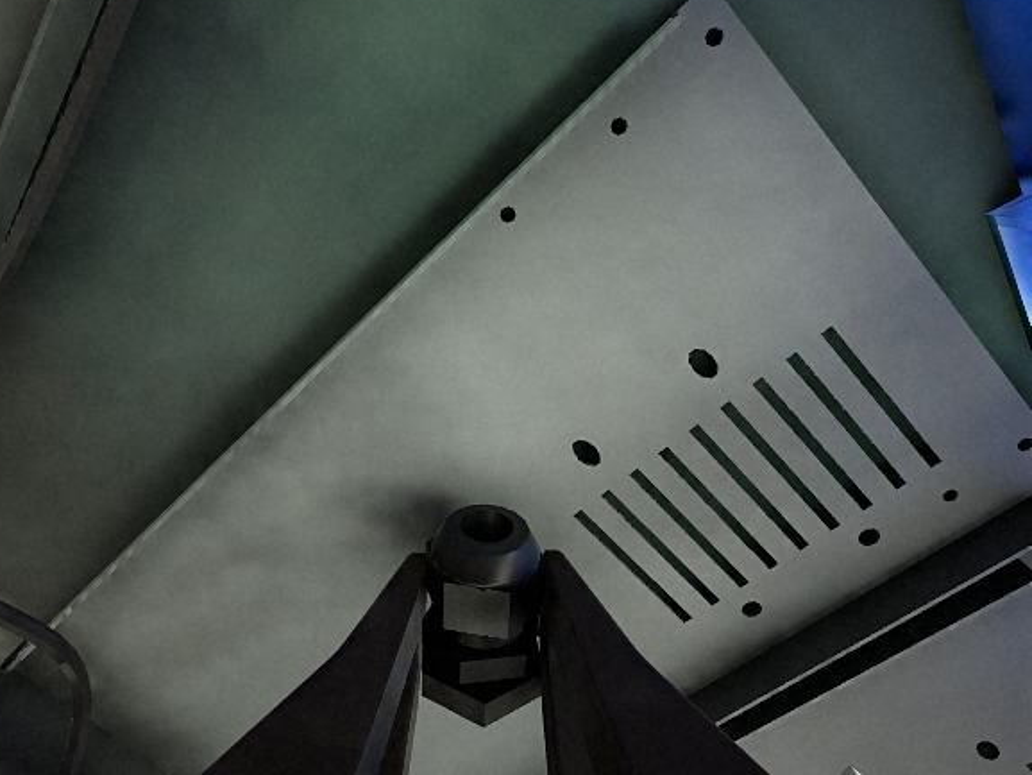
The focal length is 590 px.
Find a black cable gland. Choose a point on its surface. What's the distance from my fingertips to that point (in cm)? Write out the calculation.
Where the fingertips would meet: at (483, 578), depth ~ 10.9 cm
Black cable gland: at (464, 659), depth ~ 9.5 cm
Forward = object depth - fingertip depth = 9.5 - 10.9 = -1.4 cm
Right of the fingertips ~ -0.4 cm
Down from the fingertips ~ 0.8 cm
Distance = sqrt(forward**2 + right**2 + down**2) = sqrt((-1.4)**2 + (-0.4)**2 + 0.8**2) = 1.7 cm
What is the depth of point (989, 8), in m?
0.086
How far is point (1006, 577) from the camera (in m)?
0.111
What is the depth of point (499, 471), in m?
0.115
